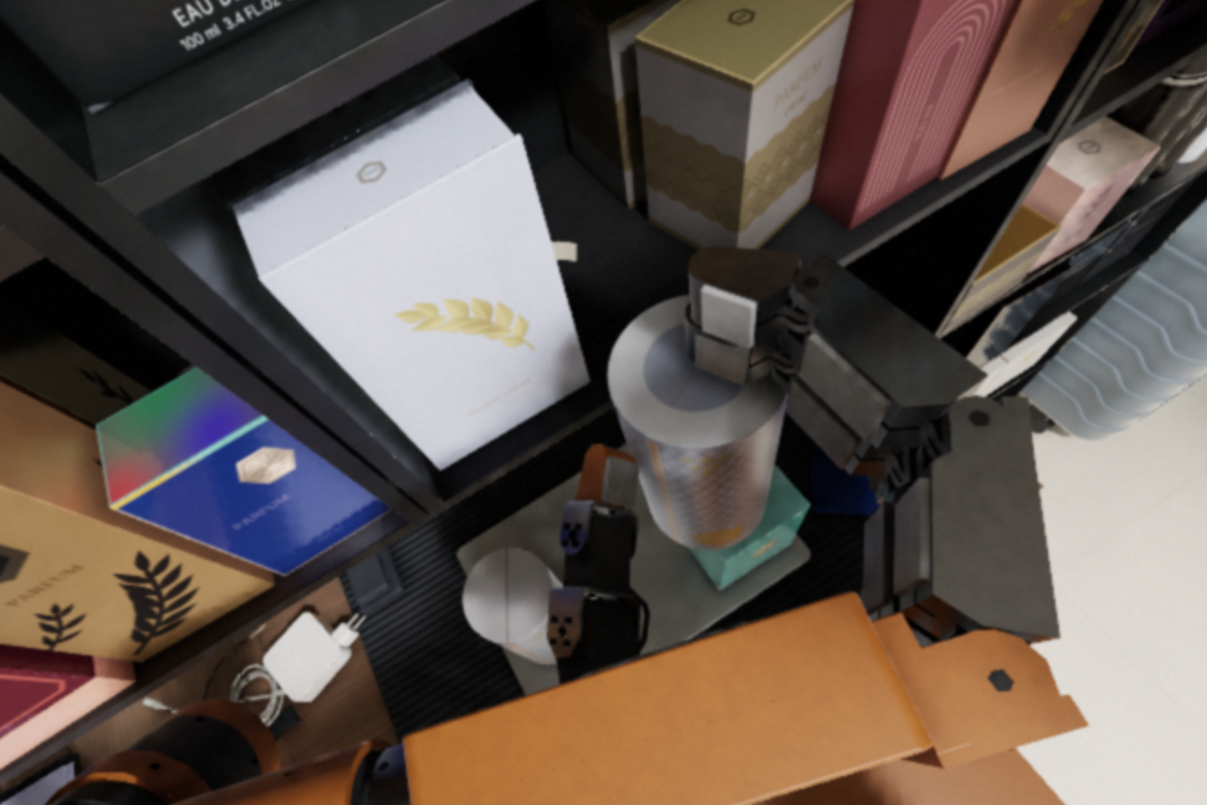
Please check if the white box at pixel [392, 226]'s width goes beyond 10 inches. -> nope
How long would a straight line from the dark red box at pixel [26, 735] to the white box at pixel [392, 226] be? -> 15.8 inches
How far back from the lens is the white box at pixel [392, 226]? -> 10.0 inches
